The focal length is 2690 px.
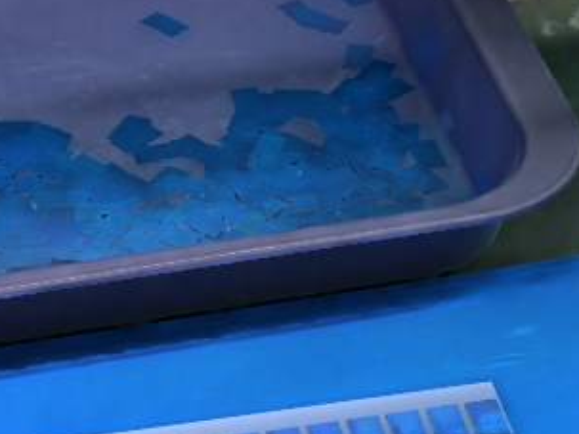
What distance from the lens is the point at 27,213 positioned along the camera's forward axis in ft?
2.28

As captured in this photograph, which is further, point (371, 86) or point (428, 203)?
point (371, 86)

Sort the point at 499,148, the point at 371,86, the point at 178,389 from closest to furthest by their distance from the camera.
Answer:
1. the point at 178,389
2. the point at 499,148
3. the point at 371,86

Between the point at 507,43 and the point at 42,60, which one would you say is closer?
the point at 507,43

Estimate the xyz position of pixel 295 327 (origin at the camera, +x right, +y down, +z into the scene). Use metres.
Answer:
(0.001, 0.027, 0.654)

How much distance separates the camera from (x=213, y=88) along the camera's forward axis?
0.75m

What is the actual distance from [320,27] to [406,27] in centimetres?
2.6

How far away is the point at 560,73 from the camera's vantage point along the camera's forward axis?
0.76 m

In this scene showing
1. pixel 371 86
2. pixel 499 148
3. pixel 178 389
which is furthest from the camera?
pixel 371 86

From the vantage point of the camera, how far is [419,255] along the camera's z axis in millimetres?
667

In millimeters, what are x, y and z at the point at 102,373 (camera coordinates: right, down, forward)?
(-45, 37, 640)

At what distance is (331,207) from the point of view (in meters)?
0.69

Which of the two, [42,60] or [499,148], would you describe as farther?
[42,60]

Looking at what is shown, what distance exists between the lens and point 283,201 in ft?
2.30

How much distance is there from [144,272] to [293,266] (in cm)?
4.2

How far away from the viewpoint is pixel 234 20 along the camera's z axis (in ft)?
2.55

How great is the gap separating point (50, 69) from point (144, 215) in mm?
81

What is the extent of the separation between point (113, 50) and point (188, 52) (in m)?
0.02

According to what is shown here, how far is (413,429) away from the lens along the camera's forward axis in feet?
2.03

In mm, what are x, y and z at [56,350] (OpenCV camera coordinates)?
(-56, 32, 648)

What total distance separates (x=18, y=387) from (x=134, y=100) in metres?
0.13

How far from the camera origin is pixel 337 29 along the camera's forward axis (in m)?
0.77

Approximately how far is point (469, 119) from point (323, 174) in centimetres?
4.2
